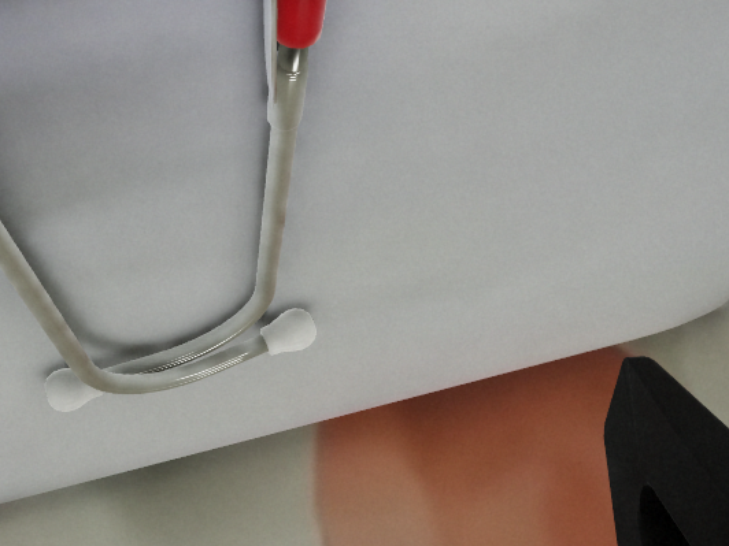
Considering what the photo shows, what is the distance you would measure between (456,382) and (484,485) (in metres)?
0.048

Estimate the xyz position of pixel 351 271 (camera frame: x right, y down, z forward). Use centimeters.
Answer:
(-0.3, 0.0, 28.0)

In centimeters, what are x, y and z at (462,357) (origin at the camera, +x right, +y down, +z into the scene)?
(3.3, 2.9, 37.2)

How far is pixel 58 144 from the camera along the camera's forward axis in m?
0.191

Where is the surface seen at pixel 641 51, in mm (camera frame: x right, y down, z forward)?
(57, -45, 227)

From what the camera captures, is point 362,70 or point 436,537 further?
point 436,537

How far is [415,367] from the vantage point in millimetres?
366

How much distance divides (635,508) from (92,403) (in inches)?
8.32

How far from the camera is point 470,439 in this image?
42.6cm

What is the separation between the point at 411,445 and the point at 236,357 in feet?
0.497

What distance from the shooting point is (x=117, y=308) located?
257mm

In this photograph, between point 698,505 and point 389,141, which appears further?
point 389,141

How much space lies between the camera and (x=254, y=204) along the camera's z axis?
233 millimetres

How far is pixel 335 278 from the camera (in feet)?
0.920

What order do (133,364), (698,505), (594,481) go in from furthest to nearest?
(594,481), (133,364), (698,505)

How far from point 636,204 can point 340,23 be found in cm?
13.9

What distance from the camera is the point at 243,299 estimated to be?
274 mm

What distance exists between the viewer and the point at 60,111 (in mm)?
183

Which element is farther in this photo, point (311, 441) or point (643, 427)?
point (311, 441)

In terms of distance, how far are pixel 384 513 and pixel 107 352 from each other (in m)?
0.159

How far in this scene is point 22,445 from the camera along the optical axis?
1.044ft

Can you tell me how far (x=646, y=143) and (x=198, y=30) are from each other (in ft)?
0.431

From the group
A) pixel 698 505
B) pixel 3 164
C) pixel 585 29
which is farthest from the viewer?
pixel 585 29
